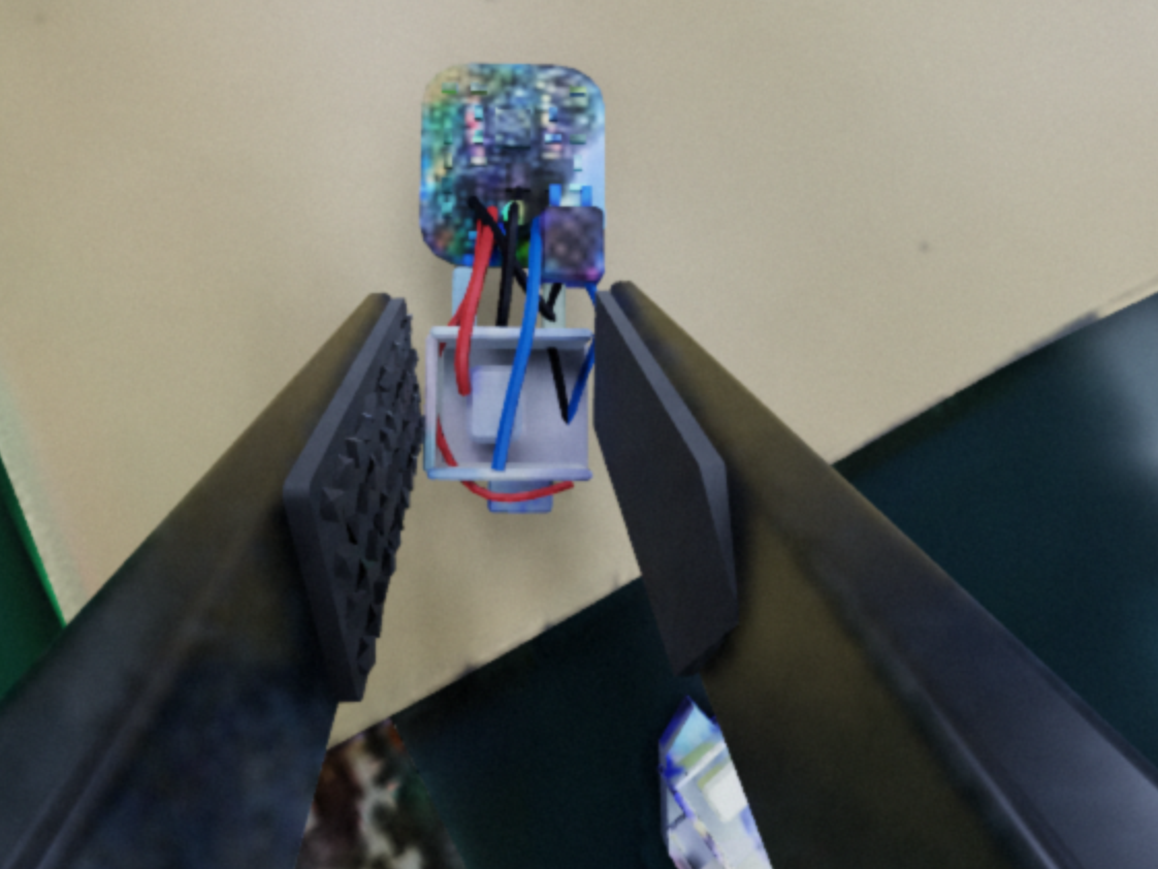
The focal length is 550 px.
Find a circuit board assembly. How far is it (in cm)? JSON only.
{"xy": [515, 436], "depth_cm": 9.8}
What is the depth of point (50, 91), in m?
0.153
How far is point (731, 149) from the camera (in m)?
0.161
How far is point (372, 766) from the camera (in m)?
0.151
